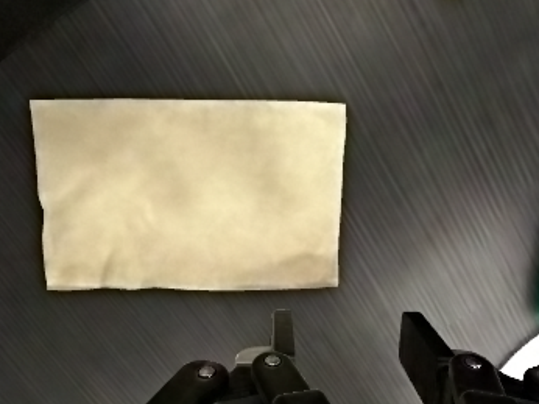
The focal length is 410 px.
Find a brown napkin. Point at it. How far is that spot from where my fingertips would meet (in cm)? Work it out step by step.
Where the fingertips would meet: at (343, 329), depth ~ 16.7 cm
Brown napkin: at (268, 197), depth ~ 22.8 cm
Forward = object depth - fingertip depth = 22.8 - 16.7 = 6.1 cm
Right of the fingertips ~ -3.1 cm
Down from the fingertips ~ -5.9 cm
Distance = sqrt(forward**2 + right**2 + down**2) = sqrt(6.1**2 + (-3.1)**2 + (-5.9)**2) = 9.0 cm
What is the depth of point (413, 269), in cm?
24.3
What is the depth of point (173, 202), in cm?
22.7
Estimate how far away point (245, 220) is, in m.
0.232
